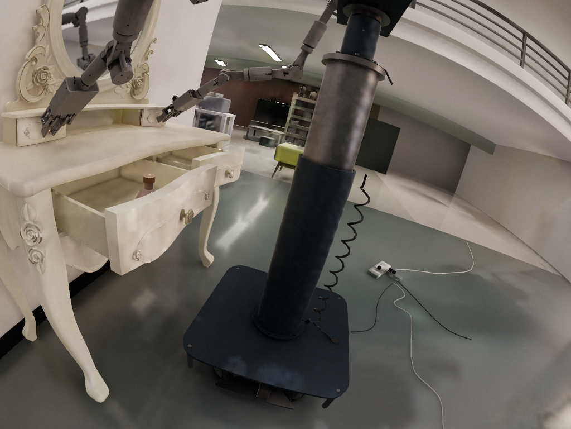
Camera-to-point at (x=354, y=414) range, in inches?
29.3 inches
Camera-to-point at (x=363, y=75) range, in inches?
19.4 inches
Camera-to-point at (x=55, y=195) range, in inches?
14.6 inches
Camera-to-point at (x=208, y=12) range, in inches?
46.6 inches
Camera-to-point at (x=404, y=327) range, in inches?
50.3 inches
